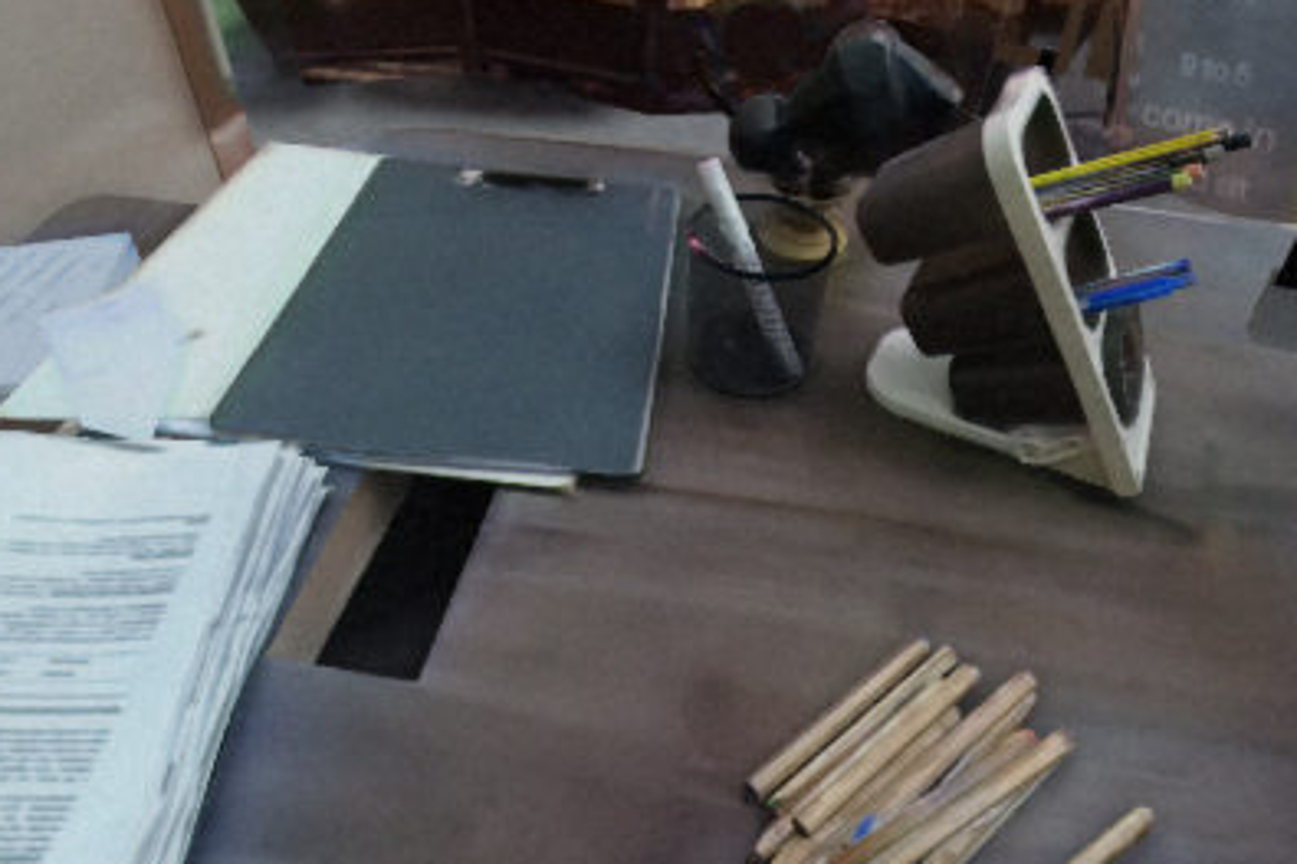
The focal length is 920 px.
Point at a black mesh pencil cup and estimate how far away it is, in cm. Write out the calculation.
Pixel: (730, 336)
Endpoints: (759, 400), (764, 194)
Apparent size = sqrt((764 - 759)^2 + (400 - 194)^2) = 206 px
Real size ≈ 13.1 cm
Distance = focal length * real size / apparent size = 920 * 13.1 / 206 = 58.5 cm
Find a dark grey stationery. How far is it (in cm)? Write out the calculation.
Pixel: (438, 267)
Endpoints: (285, 303), (662, 344)
Apparent size = sqrt((662 - 285)^2 + (344 - 303)^2) = 379 px
Real size ≈ 24.0 cm
Distance = focal length * real size / apparent size = 920 * 24.0 / 379 = 58.3 cm
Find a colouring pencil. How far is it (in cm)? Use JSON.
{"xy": [868, 819], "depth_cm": 37.0}
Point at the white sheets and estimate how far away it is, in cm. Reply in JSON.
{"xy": [165, 369], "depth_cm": 53.8}
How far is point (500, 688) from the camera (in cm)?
41.5
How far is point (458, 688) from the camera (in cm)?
41.4
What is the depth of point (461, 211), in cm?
67.9
